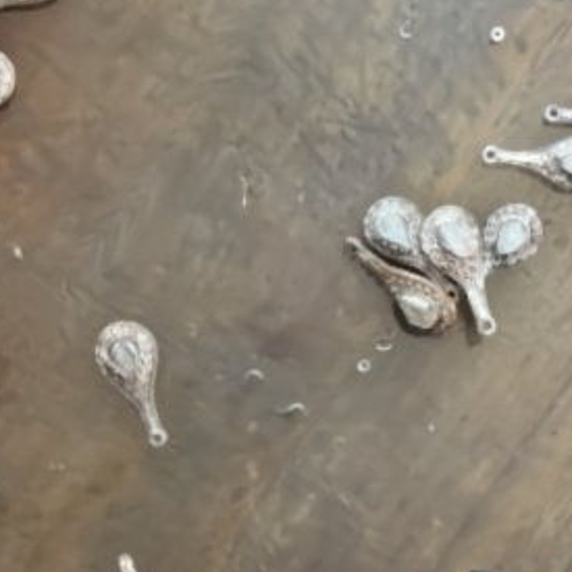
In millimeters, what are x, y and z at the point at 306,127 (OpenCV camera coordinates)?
(4, -28, 187)

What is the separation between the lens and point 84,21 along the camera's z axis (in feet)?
0.61

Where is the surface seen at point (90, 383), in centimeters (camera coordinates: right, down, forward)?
(-3.4, 1.7, 19.9)

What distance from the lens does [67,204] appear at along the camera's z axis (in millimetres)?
193

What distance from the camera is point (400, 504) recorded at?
19.8 centimetres

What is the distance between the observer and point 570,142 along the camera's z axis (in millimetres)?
182

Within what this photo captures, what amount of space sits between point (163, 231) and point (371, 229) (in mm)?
37

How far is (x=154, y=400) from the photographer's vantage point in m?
0.20

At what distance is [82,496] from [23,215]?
51mm

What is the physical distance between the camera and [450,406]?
0.19 metres

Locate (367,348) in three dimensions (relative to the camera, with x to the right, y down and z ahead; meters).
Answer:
(0.014, 0.011, 0.193)

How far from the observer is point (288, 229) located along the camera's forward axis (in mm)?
190

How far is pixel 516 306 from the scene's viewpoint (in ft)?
0.62

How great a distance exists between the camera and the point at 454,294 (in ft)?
0.62
